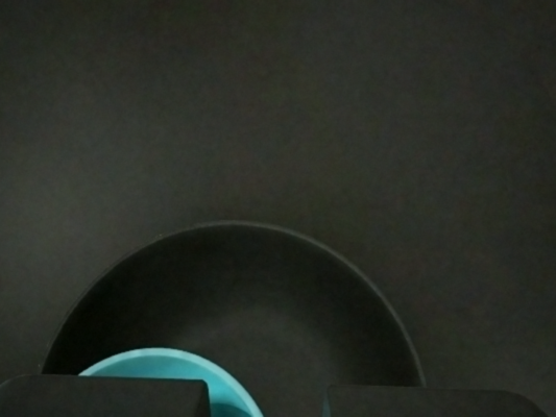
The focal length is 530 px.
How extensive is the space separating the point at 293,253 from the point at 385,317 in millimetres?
54

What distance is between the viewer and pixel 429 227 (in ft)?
0.993

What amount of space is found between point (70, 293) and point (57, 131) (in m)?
0.114

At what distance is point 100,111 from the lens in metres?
0.361

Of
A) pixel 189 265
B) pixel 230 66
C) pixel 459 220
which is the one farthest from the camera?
pixel 230 66

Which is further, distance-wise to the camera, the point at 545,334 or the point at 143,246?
the point at 545,334

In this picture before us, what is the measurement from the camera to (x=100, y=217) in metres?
0.332

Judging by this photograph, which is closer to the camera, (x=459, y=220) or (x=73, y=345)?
(x=73, y=345)

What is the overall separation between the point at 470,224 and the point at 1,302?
282mm

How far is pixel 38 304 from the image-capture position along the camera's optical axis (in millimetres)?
317

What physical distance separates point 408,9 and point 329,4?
0.054 m

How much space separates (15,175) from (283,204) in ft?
0.593

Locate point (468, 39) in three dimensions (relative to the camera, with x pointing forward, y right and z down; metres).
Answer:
(0.343, 0.125, -0.111)

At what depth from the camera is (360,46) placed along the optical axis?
35.2 cm

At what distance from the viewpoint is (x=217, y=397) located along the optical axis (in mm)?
214

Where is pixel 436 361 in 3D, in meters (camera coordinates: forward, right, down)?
(0.277, 0.083, 0.080)

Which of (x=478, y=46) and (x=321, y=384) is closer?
(x=321, y=384)

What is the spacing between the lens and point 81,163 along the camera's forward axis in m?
0.348

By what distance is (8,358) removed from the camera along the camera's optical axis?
12.13 inches

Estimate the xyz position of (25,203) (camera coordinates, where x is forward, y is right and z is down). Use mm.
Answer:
(343, -163, -3)

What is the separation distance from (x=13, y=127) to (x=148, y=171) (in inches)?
4.22

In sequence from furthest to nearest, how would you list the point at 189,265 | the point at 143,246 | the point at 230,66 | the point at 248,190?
the point at 230,66
the point at 248,190
the point at 189,265
the point at 143,246

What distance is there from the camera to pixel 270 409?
27.5cm
